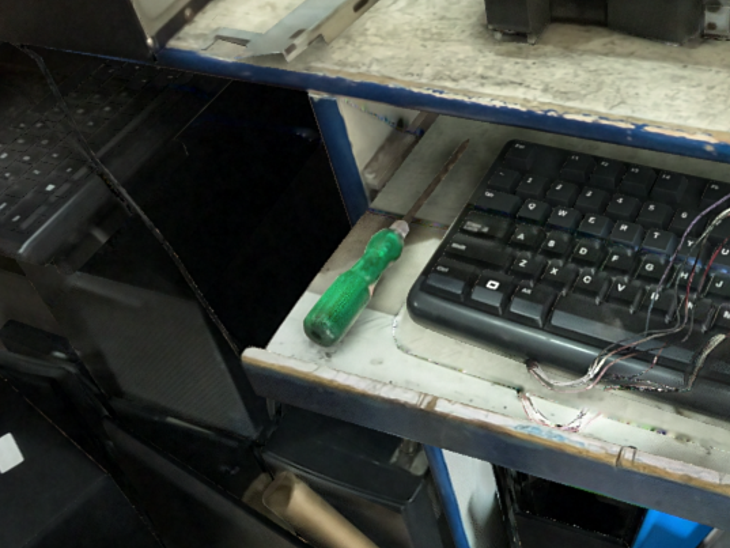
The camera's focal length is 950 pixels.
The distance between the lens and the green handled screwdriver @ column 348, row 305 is 54.0 centimeters.
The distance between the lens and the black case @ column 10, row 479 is 104.8 centimeters.
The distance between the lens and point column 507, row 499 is 95.0 centimeters.
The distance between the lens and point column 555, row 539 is 86.5 centimeters.
